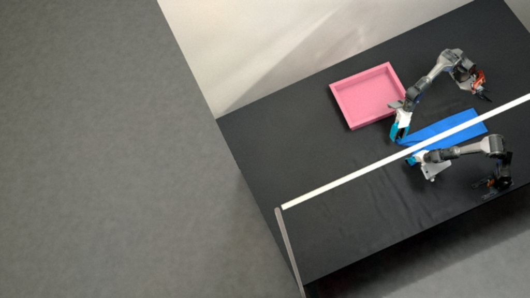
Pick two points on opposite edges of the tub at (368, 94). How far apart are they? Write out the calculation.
Real size ≈ 35.9 cm
Edges: (340, 107), (401, 83)
Size in pixels = √((401 - 340)² + (107 - 83)²) = 66 px
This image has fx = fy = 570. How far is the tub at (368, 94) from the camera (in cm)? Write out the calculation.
Depth = focal length × real size / size in pixels = 570 × 35.9 / 66 = 310.0 cm
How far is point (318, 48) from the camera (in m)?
3.078
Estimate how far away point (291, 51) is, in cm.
300.5
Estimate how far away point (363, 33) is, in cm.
313.9
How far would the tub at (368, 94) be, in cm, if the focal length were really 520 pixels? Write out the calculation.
Depth = focal length × real size / size in pixels = 520 × 35.9 / 66 = 282.8 cm
